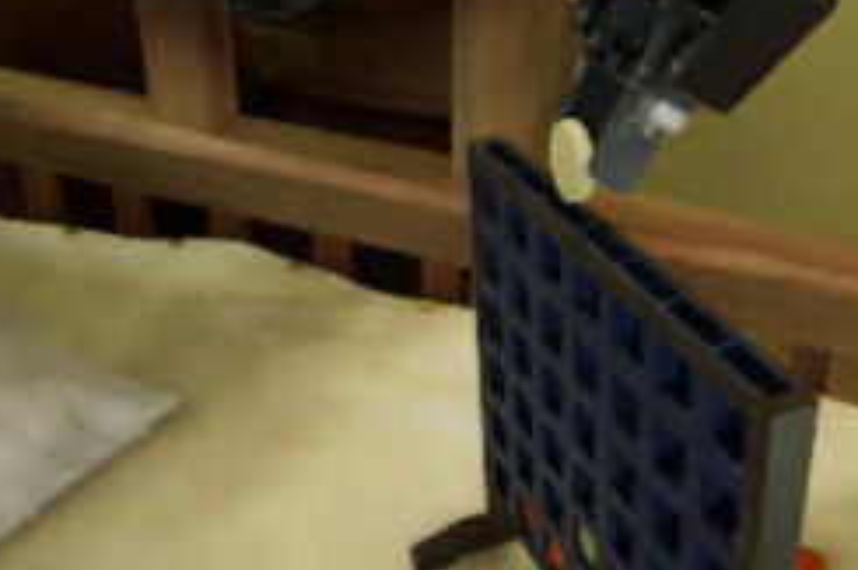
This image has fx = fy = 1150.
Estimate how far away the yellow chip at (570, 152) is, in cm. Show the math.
Actual size ≈ 3.2 cm
Endpoints: (567, 119), (575, 202)
Size in the image = √((575 - 567)² + (202 - 119)²) = 83 px
Distance = focal length · actual size / size in the image = 1150 · 3.2 / 83 = 44.3 cm
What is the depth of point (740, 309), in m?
0.82
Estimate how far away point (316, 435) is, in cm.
72.8
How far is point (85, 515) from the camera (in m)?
0.67
